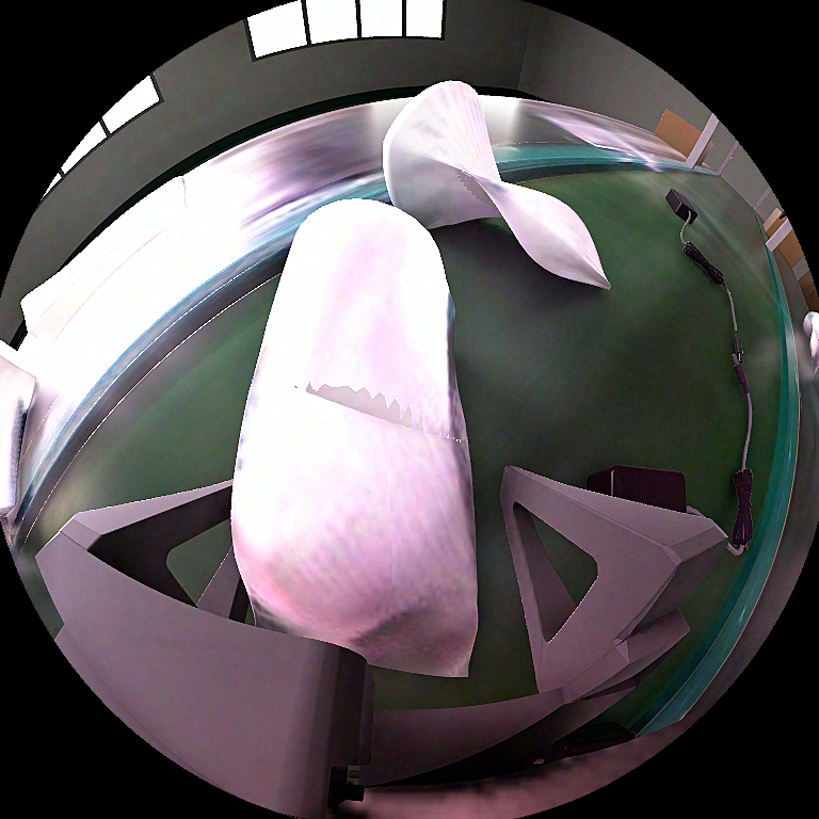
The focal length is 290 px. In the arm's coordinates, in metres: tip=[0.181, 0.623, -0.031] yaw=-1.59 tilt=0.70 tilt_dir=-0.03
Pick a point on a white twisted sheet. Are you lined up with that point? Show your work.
White twisted sheet: pixel (452, 173)
Spot straight below the gripper: (387, 488)
Offset right in the picture ≈ 0.029 m
Offset up in the picture ≈ 0.132 m
Picture right, in the arm's axes = (cos(yaw), sin(yaw)) = (cos(-1.59), sin(-1.59)) = (-0.019, -1.000)
Picture up, in the arm's axes = (-sin(yaw), cos(yaw)) = (1.000, -0.019)
Move = offset right · picture right + offset up · picture up = 0.029 · (-0.019, -1.000) + 0.132 · (1.000, -0.019) = (0.131, -0.032) m
New position = tip + move = (0.181, 0.623) + (0.131, -0.032) = (0.312, 0.591) m
Distance to move = √(0.131² + (-0.032)²) = 0.135 m
Lined up (within 0.02 m)? 0.135 ≥ 0.02, so no
